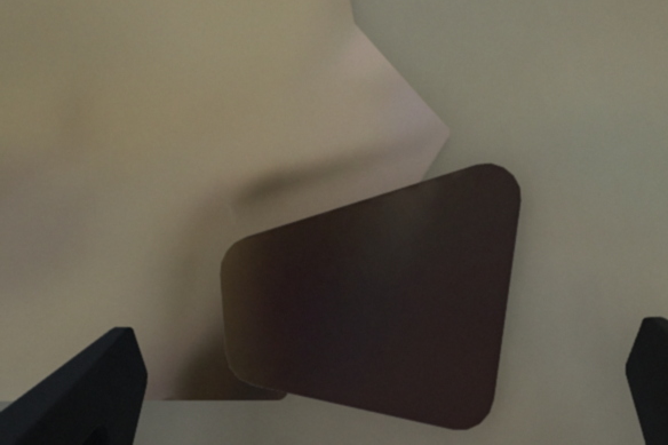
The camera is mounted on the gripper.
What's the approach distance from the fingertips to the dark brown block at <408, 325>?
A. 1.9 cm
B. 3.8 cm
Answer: A. 1.9 cm
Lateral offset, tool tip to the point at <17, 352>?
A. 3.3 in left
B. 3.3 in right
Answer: A. 3.3 in left
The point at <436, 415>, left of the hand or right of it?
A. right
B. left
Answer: A. right
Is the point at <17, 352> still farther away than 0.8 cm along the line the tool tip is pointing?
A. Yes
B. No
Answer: A. Yes
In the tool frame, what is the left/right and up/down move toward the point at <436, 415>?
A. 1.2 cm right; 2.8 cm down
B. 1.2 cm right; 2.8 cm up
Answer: A. 1.2 cm right; 2.8 cm down
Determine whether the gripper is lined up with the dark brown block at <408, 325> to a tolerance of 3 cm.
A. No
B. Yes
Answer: B. Yes
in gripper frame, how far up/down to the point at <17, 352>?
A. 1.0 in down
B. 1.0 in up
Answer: A. 1.0 in down
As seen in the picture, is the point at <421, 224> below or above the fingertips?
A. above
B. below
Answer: A. above
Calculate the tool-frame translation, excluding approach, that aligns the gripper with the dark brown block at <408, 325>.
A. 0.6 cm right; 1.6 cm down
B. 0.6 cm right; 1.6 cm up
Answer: A. 0.6 cm right; 1.6 cm down
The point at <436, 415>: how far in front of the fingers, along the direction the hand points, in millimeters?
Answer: 6 mm.
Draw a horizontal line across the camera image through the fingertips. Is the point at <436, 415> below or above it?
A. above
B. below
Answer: B. below
